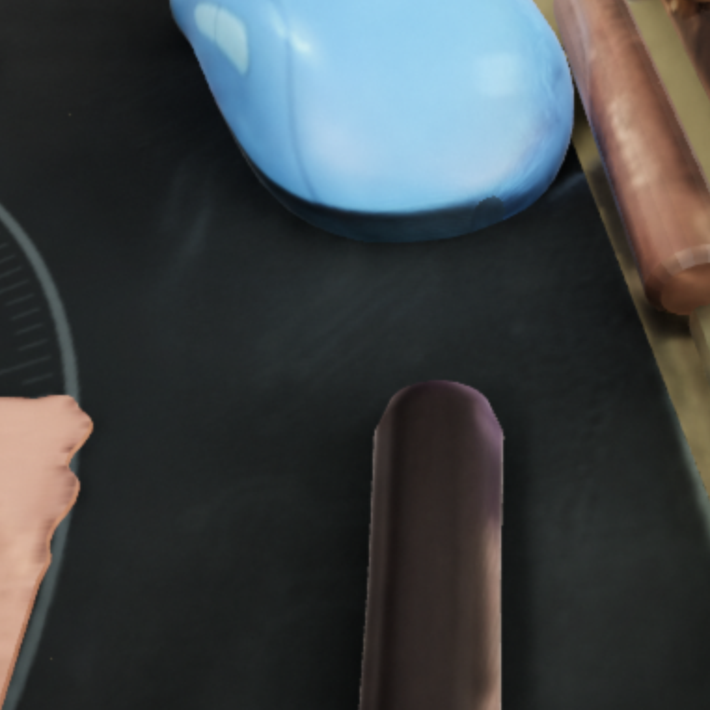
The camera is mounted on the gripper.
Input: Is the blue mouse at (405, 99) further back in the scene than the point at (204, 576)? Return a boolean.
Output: true
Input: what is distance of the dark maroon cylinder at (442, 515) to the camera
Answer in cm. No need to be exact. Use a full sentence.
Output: The dark maroon cylinder at (442, 515) appears at a camera distance of 10 cm.
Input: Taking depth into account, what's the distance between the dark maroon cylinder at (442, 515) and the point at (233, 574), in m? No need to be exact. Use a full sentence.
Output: Measured in 3D, the distance from the dark maroon cylinder at (442, 515) to the point at (233, 574) is 0.04 m.
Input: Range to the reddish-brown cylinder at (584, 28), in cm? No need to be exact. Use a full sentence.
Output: Seen from the camera, the reddish-brown cylinder at (584, 28) lies at a depth of 17 cm.
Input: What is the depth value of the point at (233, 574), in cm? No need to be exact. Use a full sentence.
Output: The depth of the point at (233, 574) is 12 cm.
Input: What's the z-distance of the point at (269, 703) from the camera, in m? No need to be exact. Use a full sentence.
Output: The depth of the point at (269, 703) is 0.11 m.
